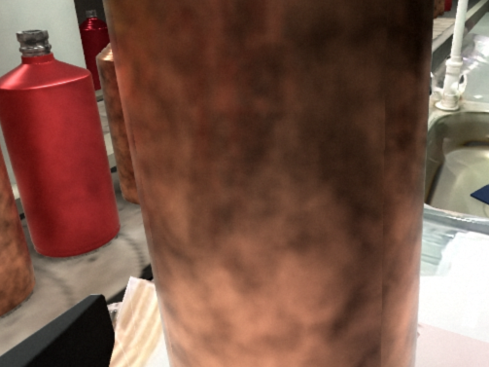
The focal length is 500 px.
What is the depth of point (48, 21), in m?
0.53
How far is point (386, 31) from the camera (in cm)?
9.8
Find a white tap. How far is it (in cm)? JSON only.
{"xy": [450, 89], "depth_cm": 92.6}
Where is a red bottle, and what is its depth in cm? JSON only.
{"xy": [29, 94], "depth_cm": 40.5}
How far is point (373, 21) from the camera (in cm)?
9.6
